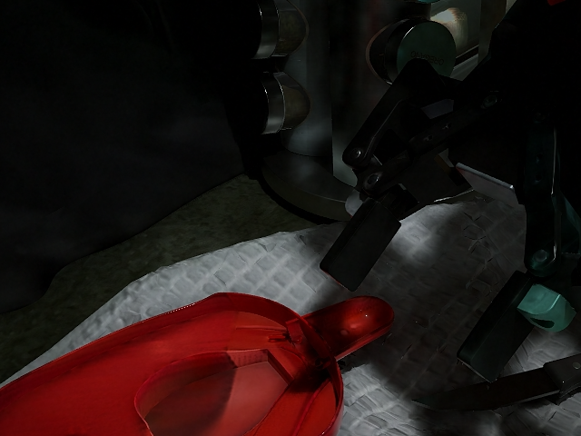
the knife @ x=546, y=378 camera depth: 16.8 in
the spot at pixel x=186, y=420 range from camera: 16.4 in
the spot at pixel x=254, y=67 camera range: 27.8 in
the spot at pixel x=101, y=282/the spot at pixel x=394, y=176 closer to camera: the spot at pixel x=394, y=176
